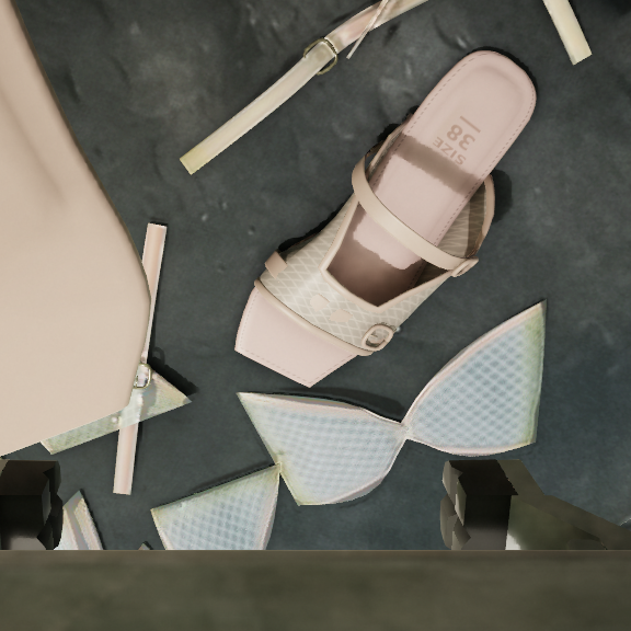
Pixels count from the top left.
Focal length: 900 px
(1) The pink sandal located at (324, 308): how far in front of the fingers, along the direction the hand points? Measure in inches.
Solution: ~14.8 inches
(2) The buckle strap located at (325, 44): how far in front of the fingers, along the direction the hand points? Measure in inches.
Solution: ~16.2 inches
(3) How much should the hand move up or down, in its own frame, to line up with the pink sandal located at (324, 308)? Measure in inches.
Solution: down 3.1 inches
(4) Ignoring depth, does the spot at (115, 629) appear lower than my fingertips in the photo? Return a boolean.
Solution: true
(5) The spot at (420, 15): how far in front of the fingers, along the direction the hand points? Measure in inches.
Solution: ~16.4 inches
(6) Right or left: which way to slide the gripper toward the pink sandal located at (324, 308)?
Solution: right
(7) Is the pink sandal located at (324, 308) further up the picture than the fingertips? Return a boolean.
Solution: true
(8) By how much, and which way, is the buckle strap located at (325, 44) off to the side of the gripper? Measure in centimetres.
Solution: right 5.3 centimetres
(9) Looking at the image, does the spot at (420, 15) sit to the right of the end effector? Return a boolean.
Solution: true
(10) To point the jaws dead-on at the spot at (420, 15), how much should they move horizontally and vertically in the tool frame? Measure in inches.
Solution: right 4.4 inches, then up 3.8 inches
